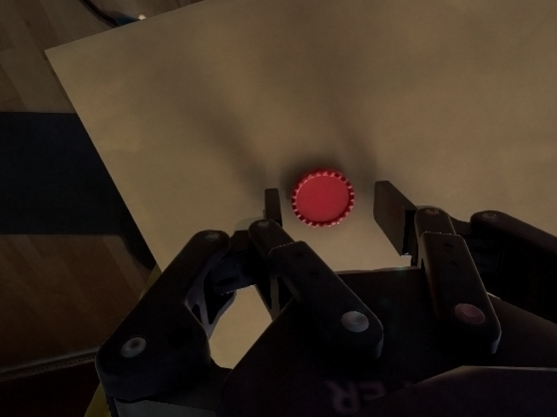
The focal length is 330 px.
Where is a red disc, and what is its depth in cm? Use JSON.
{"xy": [322, 208], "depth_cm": 17.1}
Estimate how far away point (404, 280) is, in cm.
9.2
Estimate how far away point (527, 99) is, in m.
0.156
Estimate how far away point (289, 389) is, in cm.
6.3
